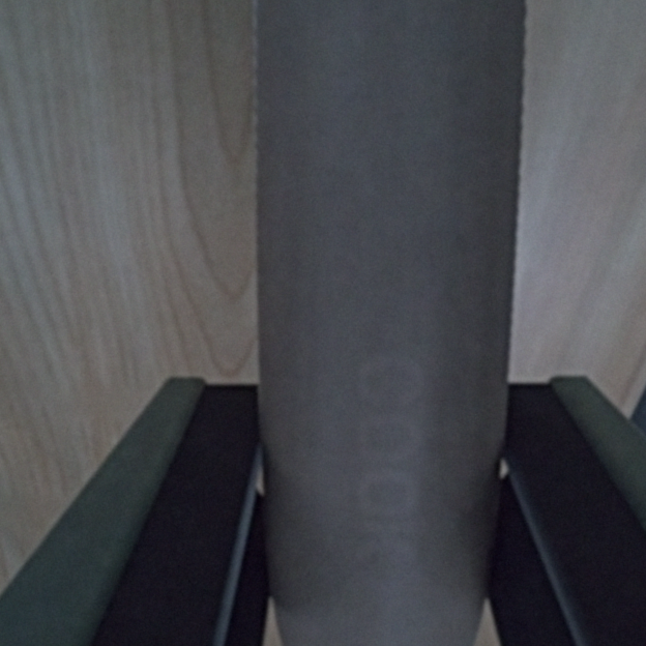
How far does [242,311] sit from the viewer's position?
18.0cm

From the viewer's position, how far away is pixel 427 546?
0.191 ft

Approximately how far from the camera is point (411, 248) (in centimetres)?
4.7

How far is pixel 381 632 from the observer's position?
6.3cm

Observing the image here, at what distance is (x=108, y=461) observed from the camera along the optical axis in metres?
0.057

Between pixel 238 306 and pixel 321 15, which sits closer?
pixel 321 15

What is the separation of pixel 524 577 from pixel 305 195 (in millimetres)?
44

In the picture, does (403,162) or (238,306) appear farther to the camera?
(238,306)

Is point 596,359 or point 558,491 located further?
point 596,359

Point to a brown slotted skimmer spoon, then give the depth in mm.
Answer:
[401,290], 48 mm

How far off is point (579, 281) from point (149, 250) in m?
0.115

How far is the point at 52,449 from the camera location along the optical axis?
0.216 m

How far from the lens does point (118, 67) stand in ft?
0.473

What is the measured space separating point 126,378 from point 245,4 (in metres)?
0.113

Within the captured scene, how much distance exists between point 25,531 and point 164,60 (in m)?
0.185

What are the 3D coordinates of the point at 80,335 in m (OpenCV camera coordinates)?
(-0.070, 0.004, 0.188)

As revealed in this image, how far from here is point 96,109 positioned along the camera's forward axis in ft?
0.491

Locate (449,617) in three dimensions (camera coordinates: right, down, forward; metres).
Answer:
(0.013, 0.030, 0.064)
